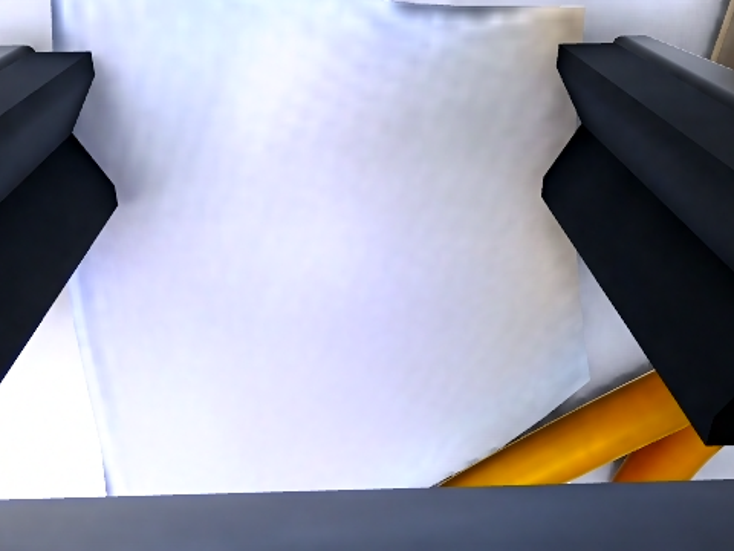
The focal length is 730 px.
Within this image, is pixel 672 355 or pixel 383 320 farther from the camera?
pixel 383 320

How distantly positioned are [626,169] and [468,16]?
2.8 cm

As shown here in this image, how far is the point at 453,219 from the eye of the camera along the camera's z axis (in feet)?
0.353

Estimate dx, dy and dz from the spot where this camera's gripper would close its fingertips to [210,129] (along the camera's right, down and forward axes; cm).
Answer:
(-1.6, 0.3, -0.7)

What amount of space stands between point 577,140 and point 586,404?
0.152 ft

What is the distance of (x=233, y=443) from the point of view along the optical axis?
0.411 feet

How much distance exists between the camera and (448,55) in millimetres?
97

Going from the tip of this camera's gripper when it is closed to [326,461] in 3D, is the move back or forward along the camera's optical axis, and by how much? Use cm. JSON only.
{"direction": "forward", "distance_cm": 2.2}

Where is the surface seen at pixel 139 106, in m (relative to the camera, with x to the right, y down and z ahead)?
(-0.031, -0.023, 0.098)

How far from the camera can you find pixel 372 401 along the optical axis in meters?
0.122

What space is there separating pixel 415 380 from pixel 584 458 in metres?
0.031

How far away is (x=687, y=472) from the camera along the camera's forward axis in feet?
0.404

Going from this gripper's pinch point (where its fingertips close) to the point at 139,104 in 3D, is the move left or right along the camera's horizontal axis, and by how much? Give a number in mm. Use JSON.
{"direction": "left", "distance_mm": 25}

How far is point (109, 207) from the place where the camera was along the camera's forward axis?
100 millimetres

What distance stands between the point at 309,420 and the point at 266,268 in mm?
29

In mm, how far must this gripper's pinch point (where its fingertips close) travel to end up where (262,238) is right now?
21

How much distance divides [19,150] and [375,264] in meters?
0.053

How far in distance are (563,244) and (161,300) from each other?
0.203ft

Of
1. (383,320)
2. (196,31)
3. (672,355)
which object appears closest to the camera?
(672,355)

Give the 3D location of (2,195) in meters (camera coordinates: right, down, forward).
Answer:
(-0.039, -0.008, 0.077)

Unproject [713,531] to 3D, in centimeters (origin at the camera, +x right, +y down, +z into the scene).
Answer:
(1.1, 0.8, 2.4)

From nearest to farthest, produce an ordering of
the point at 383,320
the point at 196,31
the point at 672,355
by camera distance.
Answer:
the point at 672,355 < the point at 196,31 < the point at 383,320

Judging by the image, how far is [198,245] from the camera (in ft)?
0.353

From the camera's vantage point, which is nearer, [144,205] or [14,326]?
[14,326]

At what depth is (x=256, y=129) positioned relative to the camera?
0.328ft

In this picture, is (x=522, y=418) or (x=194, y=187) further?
(x=522, y=418)

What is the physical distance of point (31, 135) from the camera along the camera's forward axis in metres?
0.077
